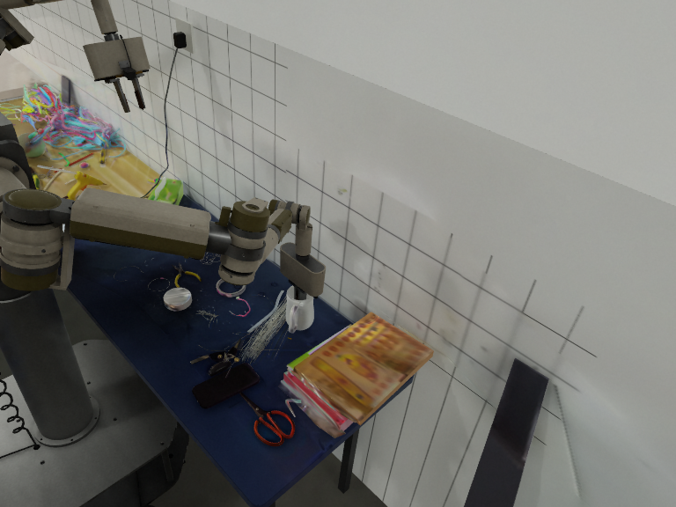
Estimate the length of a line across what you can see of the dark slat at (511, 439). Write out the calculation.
True size ~ 9.6 cm
Edges: (489, 432), (530, 446)
Size in the image = sqrt((530 - 489)**2 + (446 - 432)**2) = 43 px
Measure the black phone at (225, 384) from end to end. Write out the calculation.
True size ~ 16.1 cm
Edges: (196, 399), (254, 370)
Size in the image = sqrt((254 - 196)**2 + (399 - 370)**2) = 65 px
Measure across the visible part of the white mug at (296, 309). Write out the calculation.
True size ~ 7.9 cm
Edges: (286, 309), (314, 309)
Size in the image = 314 - 286 = 28 px
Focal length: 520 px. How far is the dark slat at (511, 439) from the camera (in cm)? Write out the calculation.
Depth = focal length * true size / size in the image = 520 * 9.6 / 43 = 116.1 cm
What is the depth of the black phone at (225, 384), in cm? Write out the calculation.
Depth = focal length * true size / size in the image = 520 * 16.1 / 65 = 128.8 cm
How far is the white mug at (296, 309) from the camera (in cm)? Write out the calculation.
Depth = focal length * true size / size in the image = 520 * 7.9 / 28 = 146.7 cm
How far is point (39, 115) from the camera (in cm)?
243.4
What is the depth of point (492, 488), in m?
1.27
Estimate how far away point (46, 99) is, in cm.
247.8
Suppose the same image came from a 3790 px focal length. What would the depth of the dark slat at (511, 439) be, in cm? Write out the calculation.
Depth = focal length * true size / size in the image = 3790 * 9.6 / 43 = 846.1 cm
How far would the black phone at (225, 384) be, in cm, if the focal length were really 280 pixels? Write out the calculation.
Depth = focal length * true size / size in the image = 280 * 16.1 / 65 = 69.4 cm
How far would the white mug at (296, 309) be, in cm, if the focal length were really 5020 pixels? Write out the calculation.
Depth = focal length * true size / size in the image = 5020 * 7.9 / 28 = 1416.4 cm
